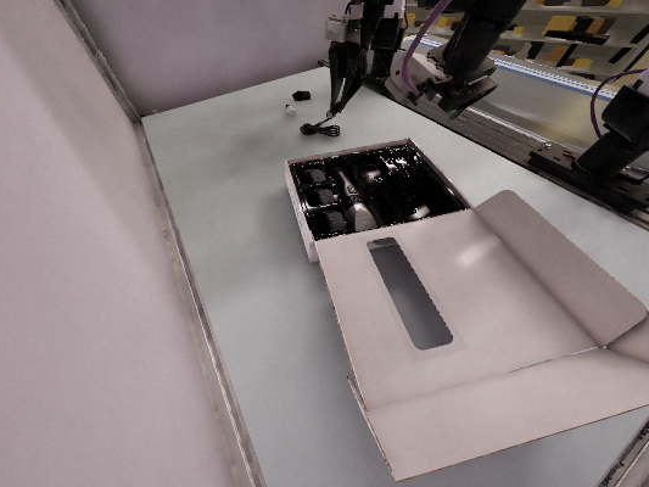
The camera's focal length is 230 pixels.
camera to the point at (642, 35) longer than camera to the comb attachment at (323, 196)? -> yes
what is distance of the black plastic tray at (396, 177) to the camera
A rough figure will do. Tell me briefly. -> Close to 0.45 meters.
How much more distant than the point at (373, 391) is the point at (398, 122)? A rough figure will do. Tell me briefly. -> Approximately 0.43 meters.
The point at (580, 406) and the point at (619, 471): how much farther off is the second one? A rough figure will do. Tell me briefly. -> My estimate is 0.08 meters.
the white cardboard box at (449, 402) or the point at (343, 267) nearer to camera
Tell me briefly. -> Should be the white cardboard box at (449, 402).
